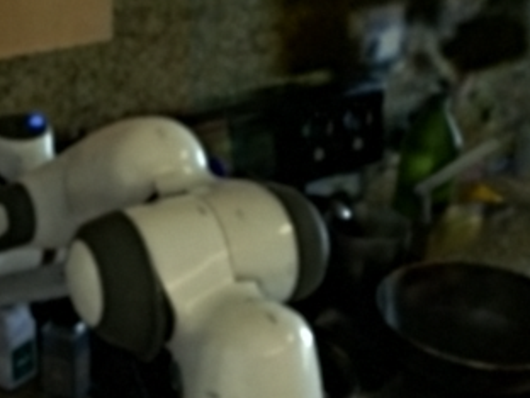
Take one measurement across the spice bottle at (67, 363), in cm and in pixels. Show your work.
Physical span: about 7.2 cm
Edges: (42, 363), (88, 363)
Apparent span = 88 - 42 = 46 px
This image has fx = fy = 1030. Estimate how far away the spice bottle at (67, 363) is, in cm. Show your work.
Depth = focal length * physical span / apparent span = 1030 * 7.2 / 46 = 161.2 cm
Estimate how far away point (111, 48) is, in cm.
169.7
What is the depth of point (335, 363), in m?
1.58
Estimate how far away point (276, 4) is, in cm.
184.8
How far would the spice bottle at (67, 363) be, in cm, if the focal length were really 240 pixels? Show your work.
Depth = focal length * physical span / apparent span = 240 * 7.2 / 46 = 37.6 cm
